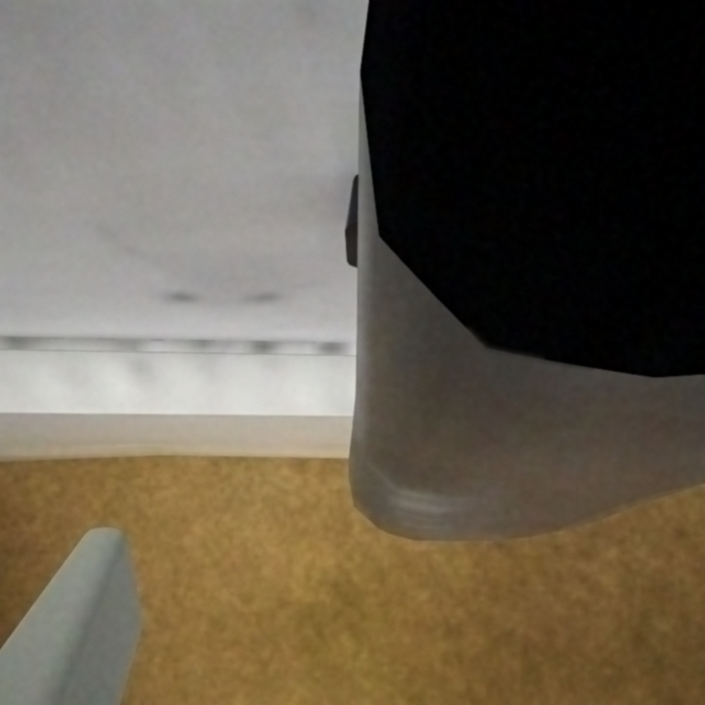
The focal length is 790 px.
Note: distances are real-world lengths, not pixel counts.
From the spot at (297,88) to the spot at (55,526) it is forty-two centimetres.
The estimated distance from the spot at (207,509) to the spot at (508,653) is nineteen centimetres.
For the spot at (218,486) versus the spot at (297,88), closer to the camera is the spot at (297,88).
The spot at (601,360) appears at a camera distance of nine centimetres.
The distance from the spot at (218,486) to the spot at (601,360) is forty centimetres.
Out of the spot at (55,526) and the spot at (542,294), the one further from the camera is the spot at (55,526).
